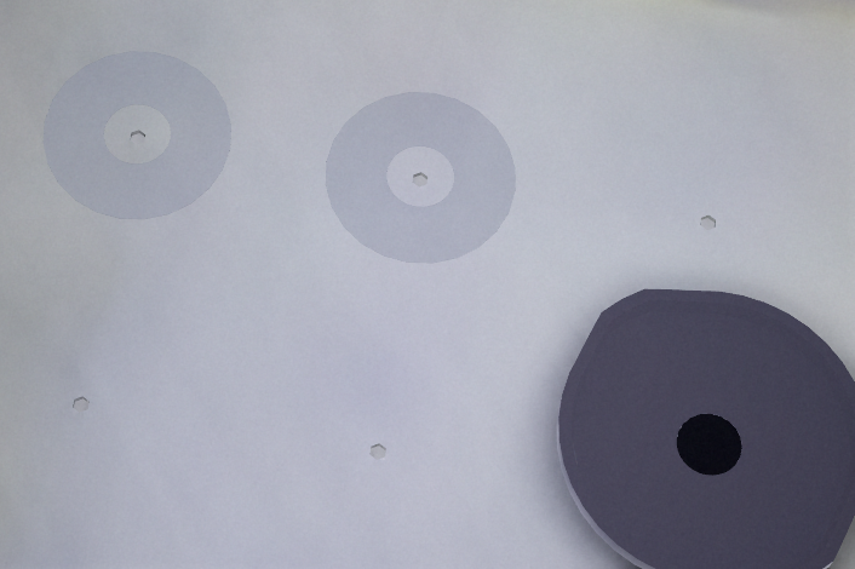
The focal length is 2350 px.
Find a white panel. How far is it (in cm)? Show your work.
Position in the image: (147, 189)
Edges: (43, 134), (231, 134)
Span in pixels = 231 - 43 = 188 px
True span ≈ 2.7 cm
Depth = focal length · true span / span in pixels = 2350 · 2.7 / 188 = 33.8 cm
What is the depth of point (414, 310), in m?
0.325
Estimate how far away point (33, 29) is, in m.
0.344
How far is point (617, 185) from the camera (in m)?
0.333
